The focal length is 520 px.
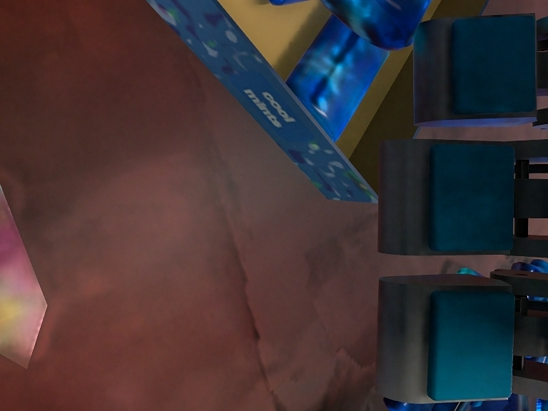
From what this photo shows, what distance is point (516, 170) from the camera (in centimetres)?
12.1

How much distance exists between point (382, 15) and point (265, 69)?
0.08 meters

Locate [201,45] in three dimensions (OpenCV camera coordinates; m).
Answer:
(-0.027, -0.060, 0.198)

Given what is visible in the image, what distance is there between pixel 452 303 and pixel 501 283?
0.02m

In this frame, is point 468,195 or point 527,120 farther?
point 527,120

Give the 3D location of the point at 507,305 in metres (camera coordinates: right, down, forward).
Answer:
(0.048, 0.021, 0.108)

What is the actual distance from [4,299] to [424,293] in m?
0.13

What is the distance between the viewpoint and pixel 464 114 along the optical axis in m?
0.12

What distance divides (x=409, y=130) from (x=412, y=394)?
0.532ft

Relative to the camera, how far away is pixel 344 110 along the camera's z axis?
0.766 feet

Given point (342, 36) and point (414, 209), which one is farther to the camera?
point (342, 36)

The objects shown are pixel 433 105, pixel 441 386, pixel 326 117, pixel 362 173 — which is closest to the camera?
pixel 441 386

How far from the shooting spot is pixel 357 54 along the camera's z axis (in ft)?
0.77

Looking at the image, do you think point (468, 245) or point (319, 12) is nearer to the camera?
point (468, 245)

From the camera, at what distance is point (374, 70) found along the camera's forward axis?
24.5 centimetres

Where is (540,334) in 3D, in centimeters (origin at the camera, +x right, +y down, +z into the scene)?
(6.0, 2.9, 11.8)

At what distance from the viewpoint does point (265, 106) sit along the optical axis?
0.695 feet

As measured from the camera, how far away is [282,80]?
0.629 ft

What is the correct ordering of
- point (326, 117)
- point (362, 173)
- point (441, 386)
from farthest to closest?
point (362, 173)
point (326, 117)
point (441, 386)

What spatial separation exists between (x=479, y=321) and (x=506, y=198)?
0.03 meters

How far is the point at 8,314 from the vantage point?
16.9 centimetres

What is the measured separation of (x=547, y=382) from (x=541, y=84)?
0.07 meters

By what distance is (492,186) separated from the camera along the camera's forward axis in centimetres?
10.8
